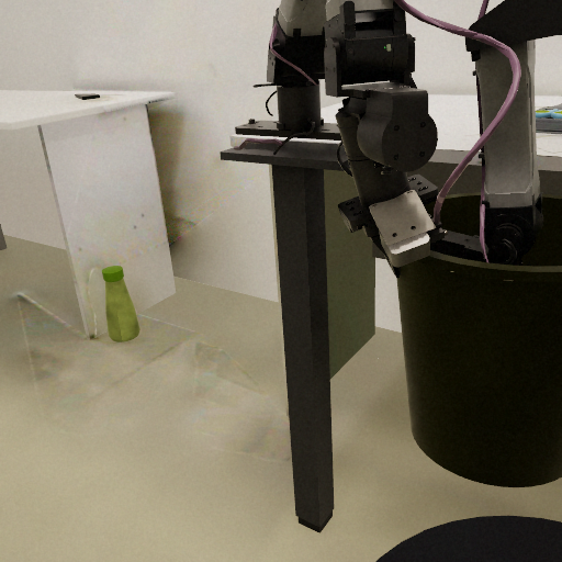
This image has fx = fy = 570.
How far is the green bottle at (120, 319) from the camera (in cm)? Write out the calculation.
Real size ≈ 20.3 cm
Edge pixels: (112, 282), (126, 341)
Size in pixels = √((126 − 112)² + (341 − 282)²) = 61 px
Distance = focal length × real size / size in pixels = 570 × 20.3 / 61 = 189.7 cm
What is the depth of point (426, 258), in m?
0.602
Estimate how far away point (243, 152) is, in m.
0.847
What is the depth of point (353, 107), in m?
0.593
